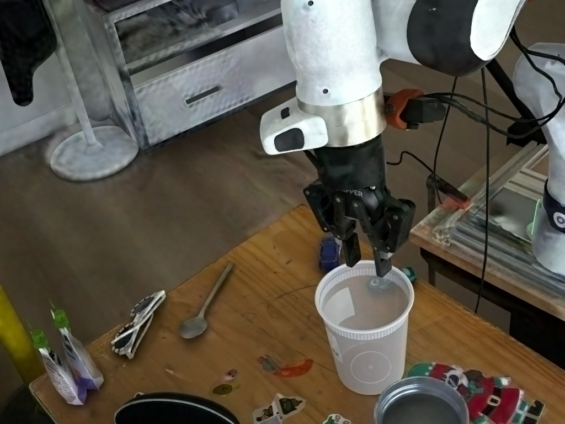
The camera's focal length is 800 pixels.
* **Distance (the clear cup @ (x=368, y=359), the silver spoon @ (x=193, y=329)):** 28.5 cm
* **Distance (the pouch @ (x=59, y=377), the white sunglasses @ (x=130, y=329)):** 12.6 cm
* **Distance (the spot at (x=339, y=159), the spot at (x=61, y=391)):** 49.3 cm
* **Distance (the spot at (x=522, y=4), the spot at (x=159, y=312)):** 66.1 cm
